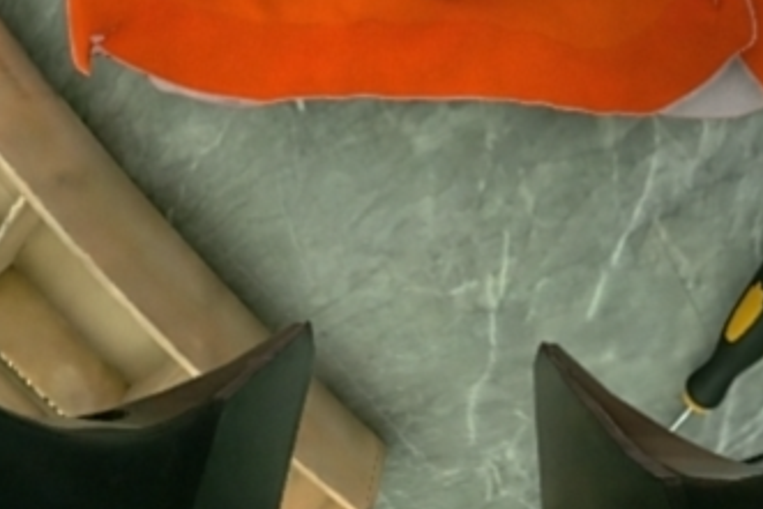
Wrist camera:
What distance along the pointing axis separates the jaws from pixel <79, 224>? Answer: 2.1 inches
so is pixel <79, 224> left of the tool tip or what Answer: yes
